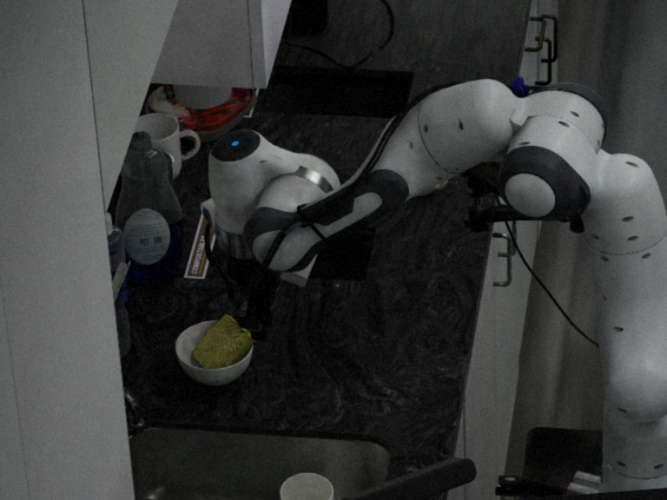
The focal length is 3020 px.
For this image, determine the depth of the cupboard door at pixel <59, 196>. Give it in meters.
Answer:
3.07
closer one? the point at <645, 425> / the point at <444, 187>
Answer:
point at <645, 425>
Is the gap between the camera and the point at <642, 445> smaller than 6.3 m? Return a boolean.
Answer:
True
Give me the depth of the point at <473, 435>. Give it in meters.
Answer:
4.81
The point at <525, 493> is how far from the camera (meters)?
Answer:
4.43
